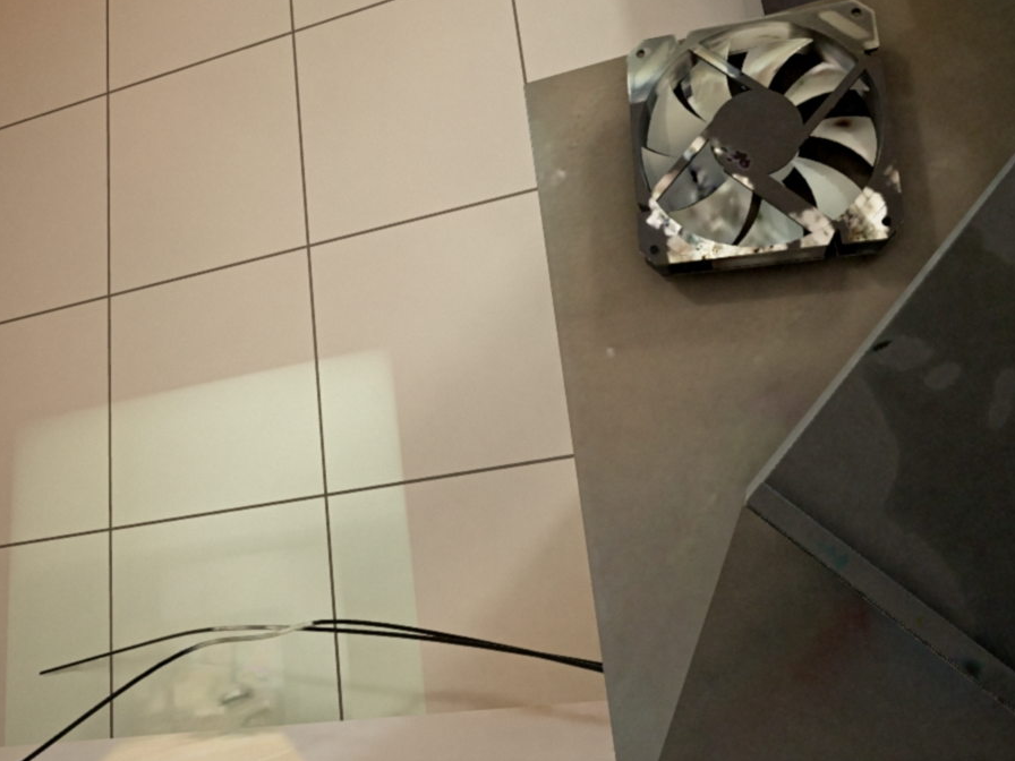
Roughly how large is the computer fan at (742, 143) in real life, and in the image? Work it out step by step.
Physical size ≈ 12.2 cm
Endpoints: (633, 159), (890, 122)
Size in pixels = √((890 − 633)² + (159 − 122)²) = 260 px
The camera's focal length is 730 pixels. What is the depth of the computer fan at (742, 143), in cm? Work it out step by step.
Distance from the camera = focal length × physical size ÷ size in pixels = 730 × 12.2 ÷ 260 = 34.3 cm
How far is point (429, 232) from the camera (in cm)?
127.9
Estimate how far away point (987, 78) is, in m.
0.353
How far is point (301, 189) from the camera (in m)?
1.369
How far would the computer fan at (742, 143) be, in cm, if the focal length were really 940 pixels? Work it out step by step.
Distance from the camera = focal length × physical size ÷ size in pixels = 940 × 12.2 ÷ 260 = 44.1 cm
